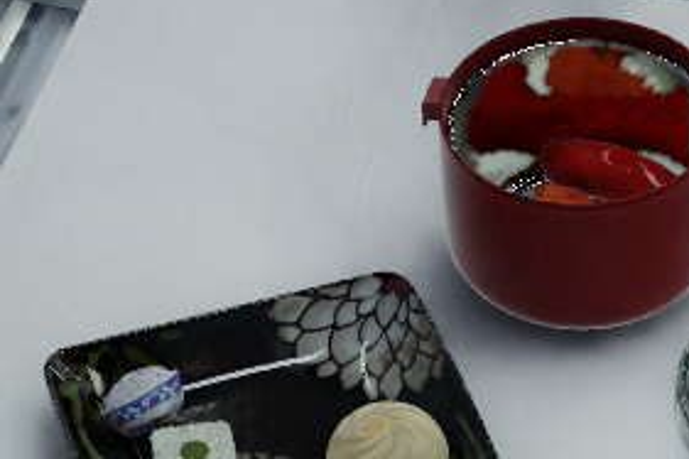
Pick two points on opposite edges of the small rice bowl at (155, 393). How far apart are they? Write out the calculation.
True size: about 3.5 cm
Edges: (108, 395), (178, 407)
Size in pixels = sqrt((178 - 108)^2 + (407 - 395)^2) = 71 px
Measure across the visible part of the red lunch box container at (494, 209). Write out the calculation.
True size: about 16.7 cm
Edges: (559, 17), (623, 323)
Size in pixels = sqrt((623 - 559)^2 + (323 - 17)^2) = 313 px
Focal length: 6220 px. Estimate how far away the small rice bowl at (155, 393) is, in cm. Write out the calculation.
Depth = focal length * true size / size in pixels = 6220 * 3.5 / 71 = 306.6 cm
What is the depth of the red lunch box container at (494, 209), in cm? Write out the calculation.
Depth = focal length * true size / size in pixels = 6220 * 16.7 / 313 = 331.9 cm
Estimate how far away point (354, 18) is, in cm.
334.7
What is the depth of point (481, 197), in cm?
311.1
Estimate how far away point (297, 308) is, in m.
3.143
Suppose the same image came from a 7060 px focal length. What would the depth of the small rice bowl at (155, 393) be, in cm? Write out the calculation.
Depth = focal length * true size / size in pixels = 7060 * 3.5 / 71 = 348.0 cm
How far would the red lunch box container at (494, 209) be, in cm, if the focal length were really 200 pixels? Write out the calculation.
Depth = focal length * true size / size in pixels = 200 * 16.7 / 313 = 10.7 cm
